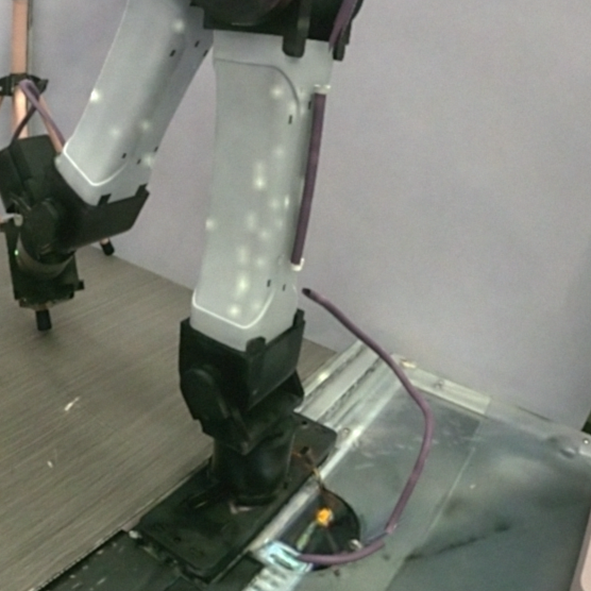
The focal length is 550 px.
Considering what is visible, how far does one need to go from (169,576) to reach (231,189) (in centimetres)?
27.6

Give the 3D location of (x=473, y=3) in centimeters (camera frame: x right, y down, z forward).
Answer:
(18.9, -30.0, 49.5)

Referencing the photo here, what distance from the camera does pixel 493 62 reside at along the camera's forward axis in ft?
1.669

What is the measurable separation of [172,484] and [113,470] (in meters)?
0.055

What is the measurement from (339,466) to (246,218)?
0.890ft

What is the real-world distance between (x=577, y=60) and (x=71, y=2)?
77.2 cm

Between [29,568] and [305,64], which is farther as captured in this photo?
[29,568]

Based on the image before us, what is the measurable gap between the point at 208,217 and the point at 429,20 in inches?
14.45

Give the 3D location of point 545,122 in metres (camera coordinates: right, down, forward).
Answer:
(0.257, -0.174, 0.503)

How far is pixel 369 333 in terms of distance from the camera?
70.4 cm

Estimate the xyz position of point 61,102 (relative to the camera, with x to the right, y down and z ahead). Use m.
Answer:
(-0.410, -0.344, 0.869)

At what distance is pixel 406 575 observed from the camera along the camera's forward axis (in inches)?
15.09

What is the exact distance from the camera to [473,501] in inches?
18.24

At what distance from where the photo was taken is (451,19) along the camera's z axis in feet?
1.686

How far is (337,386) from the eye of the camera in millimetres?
612

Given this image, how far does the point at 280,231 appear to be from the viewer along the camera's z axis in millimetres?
328

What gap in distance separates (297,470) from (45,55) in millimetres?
841

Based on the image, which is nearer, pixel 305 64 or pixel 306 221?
pixel 305 64

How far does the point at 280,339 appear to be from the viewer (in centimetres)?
37.1

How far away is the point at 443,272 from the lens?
0.622 meters
